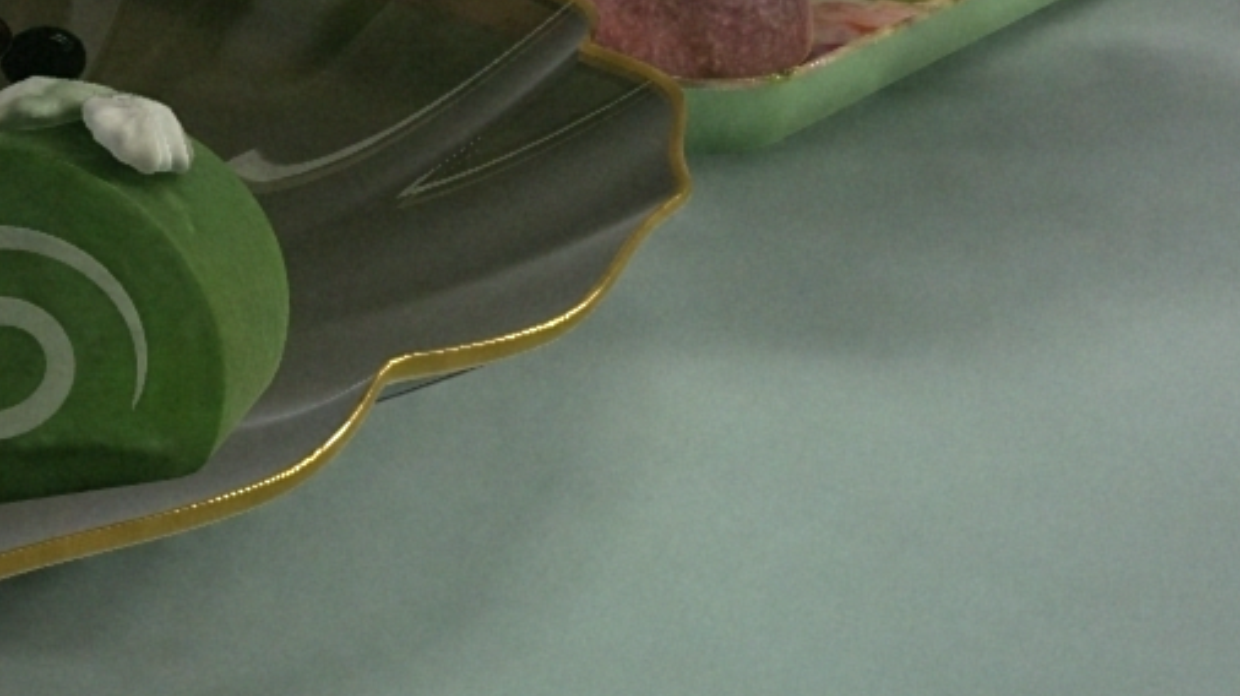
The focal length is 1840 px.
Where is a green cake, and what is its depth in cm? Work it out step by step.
Pixel: (148, 263)
Endpoints: (69, 31), (69, 495)
Apparent span = 495 − 31 = 464 px
Actual span ≈ 5.8 cm
Depth = focal length × actual span / apparent span = 1840 × 5.8 / 464 = 23.0 cm
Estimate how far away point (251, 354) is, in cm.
23.3
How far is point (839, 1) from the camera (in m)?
0.44
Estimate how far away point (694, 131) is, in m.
0.36
